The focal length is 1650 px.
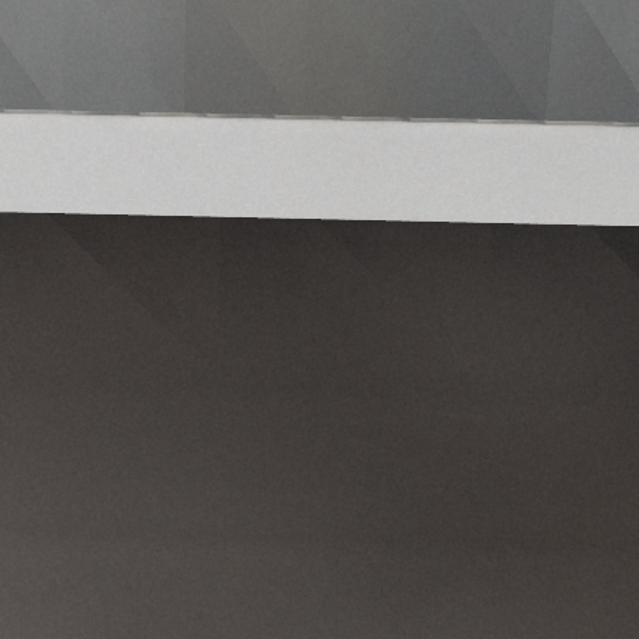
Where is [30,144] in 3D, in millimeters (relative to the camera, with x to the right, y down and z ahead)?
(-103, -62, 581)

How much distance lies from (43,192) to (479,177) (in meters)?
0.156

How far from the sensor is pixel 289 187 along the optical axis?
0.592 meters

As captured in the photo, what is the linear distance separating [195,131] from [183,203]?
2.7cm

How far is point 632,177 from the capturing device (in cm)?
59.8

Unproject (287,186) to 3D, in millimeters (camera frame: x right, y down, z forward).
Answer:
(-11, -48, 592)

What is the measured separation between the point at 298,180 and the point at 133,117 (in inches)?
2.50

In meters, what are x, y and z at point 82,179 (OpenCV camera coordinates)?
(-0.085, -0.050, 0.586)

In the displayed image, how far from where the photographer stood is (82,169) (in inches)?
23.03

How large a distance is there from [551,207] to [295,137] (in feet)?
0.314

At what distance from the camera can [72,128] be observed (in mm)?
579

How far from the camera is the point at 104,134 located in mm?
581

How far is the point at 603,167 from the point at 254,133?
0.410 feet

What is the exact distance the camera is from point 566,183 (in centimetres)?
59.7

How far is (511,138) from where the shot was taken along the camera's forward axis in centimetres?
59.0

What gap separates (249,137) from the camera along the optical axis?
1.917ft

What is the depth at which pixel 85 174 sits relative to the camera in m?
0.586
